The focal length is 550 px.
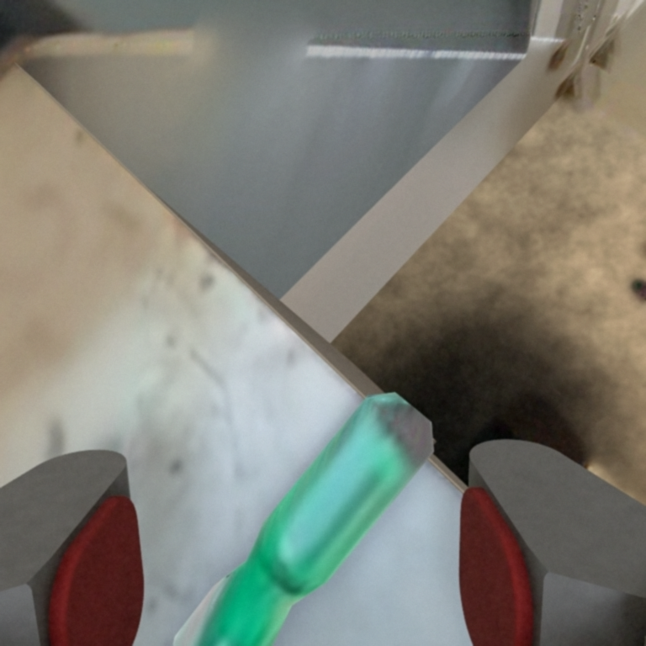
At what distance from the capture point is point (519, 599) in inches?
3.15

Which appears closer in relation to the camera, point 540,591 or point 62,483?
point 540,591

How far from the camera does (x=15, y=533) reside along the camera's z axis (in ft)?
0.289

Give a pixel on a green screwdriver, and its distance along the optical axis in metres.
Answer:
[285,560], 0.131 metres

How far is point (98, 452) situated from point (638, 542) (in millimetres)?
102

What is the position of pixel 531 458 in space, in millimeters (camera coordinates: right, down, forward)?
(42, 27, 109)

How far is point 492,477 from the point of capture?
4.02 inches

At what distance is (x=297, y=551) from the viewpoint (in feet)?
0.428

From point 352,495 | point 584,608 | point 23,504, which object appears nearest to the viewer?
point 584,608

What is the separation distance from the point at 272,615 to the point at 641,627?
8.8cm

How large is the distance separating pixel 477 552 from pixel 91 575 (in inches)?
2.62

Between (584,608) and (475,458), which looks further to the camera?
(475,458)

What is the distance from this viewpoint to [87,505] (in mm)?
96

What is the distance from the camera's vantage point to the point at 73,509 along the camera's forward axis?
9.5 cm

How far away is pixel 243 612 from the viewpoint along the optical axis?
132 mm

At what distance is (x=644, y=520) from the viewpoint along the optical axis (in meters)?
0.087

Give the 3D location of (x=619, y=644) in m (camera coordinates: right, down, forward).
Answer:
(0.039, 0.043, 0.073)

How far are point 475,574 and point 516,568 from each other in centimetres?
2.1
